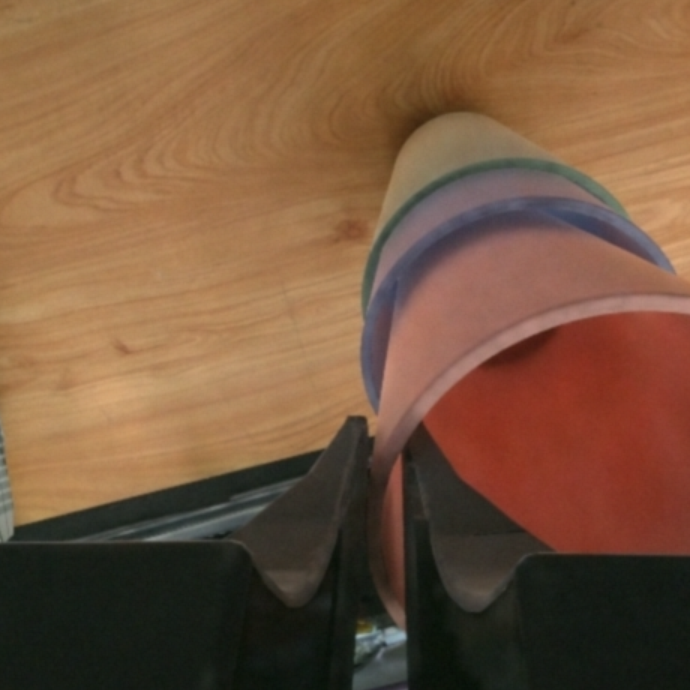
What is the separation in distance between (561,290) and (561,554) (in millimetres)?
88

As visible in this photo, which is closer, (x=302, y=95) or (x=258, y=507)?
(x=302, y=95)

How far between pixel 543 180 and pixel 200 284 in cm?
21.2

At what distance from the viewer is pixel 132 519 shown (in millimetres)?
447

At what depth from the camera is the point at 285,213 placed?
0.35m

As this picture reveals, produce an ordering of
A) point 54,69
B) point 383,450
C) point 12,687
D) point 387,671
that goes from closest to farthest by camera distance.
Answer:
point 12,687
point 383,450
point 54,69
point 387,671

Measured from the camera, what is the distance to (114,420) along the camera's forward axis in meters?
0.40

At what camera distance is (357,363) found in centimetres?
38.5

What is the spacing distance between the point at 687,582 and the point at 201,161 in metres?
0.33

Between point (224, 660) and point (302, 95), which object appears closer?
point (224, 660)

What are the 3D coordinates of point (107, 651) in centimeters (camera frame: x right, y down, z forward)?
(-1.1, 1.4, 3.5)

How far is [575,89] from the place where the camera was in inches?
12.71

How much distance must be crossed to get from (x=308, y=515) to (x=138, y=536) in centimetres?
37.7

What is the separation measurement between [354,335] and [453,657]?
0.32 meters

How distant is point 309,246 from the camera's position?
357mm

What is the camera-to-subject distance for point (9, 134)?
33.6 centimetres

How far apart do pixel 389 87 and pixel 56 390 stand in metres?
0.23

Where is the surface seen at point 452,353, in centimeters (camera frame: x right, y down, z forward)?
(1.8, 0.1, 12.0)

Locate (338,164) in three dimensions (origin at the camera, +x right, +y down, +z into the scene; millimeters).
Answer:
(-3, -82, 339)

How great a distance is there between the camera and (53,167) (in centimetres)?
34.2

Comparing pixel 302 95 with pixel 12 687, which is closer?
pixel 12 687

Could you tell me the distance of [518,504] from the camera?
0.632ft

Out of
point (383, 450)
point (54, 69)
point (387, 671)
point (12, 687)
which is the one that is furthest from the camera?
point (387, 671)
